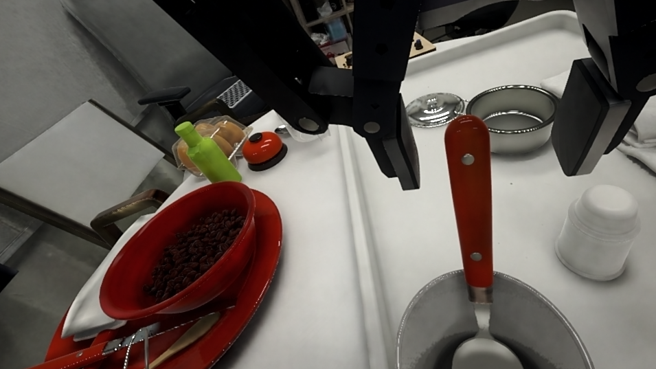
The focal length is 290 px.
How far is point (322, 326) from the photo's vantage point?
0.879 ft

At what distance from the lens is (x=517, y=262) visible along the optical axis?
228 millimetres

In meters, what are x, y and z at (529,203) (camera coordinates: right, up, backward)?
(0.198, -0.017, -0.256)

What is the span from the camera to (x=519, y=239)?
23.9 cm

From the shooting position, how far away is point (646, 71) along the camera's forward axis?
5.3 centimetres

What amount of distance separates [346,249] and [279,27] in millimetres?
263

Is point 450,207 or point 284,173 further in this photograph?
point 284,173

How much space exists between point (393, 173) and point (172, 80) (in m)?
1.618

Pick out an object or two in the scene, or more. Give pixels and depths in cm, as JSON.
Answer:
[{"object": "white small bottle", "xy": [599, 209], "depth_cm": 16.4}, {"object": "red-handled utensil", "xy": [499, 367], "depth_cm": 16.7}, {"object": "white flat panel", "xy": [97, 149], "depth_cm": 111.6}]

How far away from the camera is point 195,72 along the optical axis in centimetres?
155.9

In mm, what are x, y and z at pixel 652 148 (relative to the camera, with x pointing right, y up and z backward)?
(316, 35, -234)

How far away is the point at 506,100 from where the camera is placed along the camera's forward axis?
13.33 inches

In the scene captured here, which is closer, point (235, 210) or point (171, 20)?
point (235, 210)

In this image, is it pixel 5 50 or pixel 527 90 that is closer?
pixel 527 90

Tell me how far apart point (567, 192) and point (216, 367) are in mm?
361

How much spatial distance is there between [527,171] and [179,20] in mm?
329

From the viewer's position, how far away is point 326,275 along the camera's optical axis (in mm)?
300

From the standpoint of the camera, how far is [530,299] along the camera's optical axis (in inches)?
5.29
